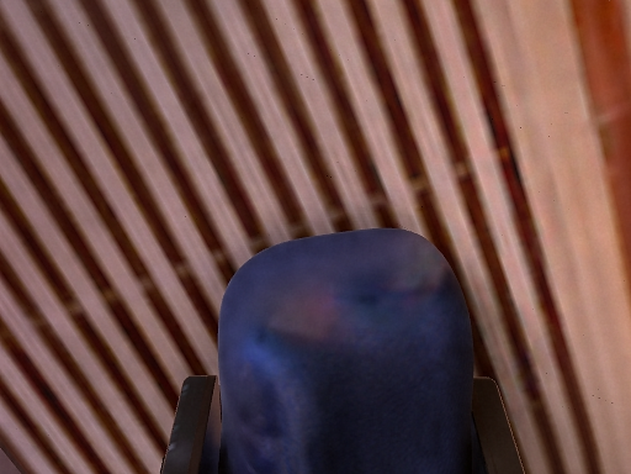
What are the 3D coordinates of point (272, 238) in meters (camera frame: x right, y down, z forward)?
(-0.008, 0.000, 0.147)

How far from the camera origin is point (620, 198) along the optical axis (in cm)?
14.2

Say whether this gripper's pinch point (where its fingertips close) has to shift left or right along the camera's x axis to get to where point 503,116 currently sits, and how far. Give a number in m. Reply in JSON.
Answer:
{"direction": "right", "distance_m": 0.029}

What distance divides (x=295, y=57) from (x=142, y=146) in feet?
0.11

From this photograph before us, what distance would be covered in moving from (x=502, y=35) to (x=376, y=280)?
47 mm

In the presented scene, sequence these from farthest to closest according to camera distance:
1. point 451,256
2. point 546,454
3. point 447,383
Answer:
point 546,454 → point 451,256 → point 447,383

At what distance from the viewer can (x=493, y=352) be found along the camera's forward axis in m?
0.16

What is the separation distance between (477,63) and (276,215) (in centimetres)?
4.6

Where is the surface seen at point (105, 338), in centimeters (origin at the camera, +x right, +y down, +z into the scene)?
(-4.4, 2.1, 15.8)

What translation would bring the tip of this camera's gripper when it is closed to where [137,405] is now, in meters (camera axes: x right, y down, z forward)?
(-0.044, 0.002, 0.006)

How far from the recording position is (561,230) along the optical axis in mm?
146

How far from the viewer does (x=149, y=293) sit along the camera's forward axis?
0.500 ft

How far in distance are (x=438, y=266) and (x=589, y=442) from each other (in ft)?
0.25

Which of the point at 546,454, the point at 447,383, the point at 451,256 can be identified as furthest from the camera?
the point at 546,454

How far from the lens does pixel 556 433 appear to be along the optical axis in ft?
0.56

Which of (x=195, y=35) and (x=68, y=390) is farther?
(x=68, y=390)

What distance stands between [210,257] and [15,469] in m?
0.07

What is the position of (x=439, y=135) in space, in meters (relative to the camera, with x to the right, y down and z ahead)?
(0.022, -0.018, 0.136)

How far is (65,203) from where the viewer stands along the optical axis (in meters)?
0.14

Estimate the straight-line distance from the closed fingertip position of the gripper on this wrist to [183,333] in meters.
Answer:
0.04

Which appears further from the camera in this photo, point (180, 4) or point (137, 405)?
point (137, 405)

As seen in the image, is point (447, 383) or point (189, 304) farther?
point (189, 304)

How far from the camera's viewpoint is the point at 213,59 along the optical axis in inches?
5.11

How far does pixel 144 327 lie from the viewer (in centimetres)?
15.7

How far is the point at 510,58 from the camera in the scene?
0.13m
